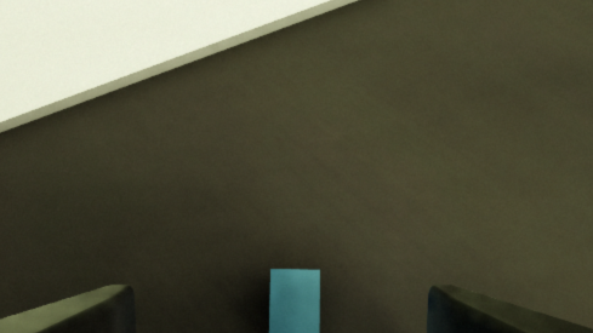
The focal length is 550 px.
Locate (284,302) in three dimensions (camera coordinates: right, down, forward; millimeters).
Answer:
(-3, 33, 130)

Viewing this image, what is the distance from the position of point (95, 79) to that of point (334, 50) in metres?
0.075

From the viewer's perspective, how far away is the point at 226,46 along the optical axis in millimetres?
176

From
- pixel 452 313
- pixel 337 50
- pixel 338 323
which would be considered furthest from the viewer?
pixel 337 50

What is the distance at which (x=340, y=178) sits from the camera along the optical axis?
0.543ft

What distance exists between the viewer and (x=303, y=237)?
6.33 inches

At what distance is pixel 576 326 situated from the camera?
72 mm

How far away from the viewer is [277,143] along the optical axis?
0.554 feet

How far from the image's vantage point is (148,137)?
6.71 inches

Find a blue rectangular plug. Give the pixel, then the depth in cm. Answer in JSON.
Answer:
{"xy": [300, 306], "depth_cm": 13.0}

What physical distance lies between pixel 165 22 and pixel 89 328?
0.117 m

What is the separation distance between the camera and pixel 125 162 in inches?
6.63

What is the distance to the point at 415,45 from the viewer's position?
0.578 feet

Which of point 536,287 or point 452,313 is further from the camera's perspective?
point 536,287

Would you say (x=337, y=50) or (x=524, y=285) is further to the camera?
(x=337, y=50)

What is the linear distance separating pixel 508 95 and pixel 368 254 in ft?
0.216

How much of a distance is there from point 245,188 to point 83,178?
1.99 inches

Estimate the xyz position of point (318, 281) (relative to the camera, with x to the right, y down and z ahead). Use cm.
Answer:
(0.5, 2.8, 13.1)
